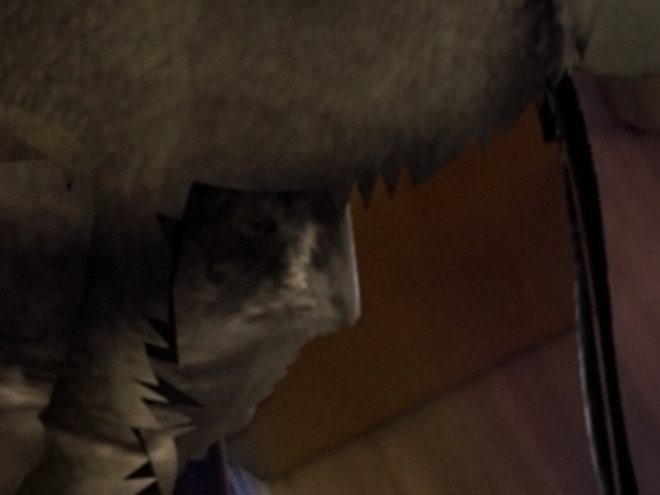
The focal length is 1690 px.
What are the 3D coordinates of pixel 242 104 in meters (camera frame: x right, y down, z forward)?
(-0.007, -0.012, 0.141)

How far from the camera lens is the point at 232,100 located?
0.141 meters

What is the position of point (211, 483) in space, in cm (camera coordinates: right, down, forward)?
(-1.1, 2.2, 15.9)

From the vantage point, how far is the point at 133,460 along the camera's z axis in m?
0.140

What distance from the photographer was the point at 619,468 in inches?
8.99

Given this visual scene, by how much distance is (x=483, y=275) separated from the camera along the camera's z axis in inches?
58.76

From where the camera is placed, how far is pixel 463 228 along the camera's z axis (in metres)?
1.369

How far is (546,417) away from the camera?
1.733 m

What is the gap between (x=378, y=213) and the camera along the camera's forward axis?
126.2cm

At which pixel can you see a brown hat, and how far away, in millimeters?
(0, 107), 142 millimeters

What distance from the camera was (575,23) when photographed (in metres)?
0.159
